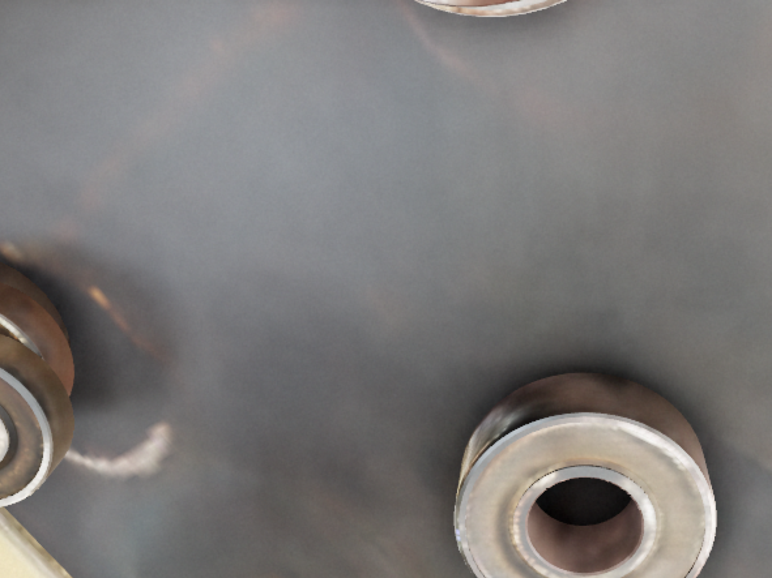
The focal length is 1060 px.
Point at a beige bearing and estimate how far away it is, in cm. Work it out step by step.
Location: (647, 534)
Endpoints: (456, 501), (714, 501)
Span in pixels = 714 - 456 = 258 px
Real span ≈ 3.3 cm
Distance from the camera = focal length * real span / span in pixels = 1060 * 3.3 / 258 = 13.6 cm
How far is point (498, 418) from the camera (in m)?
0.140
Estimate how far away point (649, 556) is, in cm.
14.2
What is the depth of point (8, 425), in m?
0.127
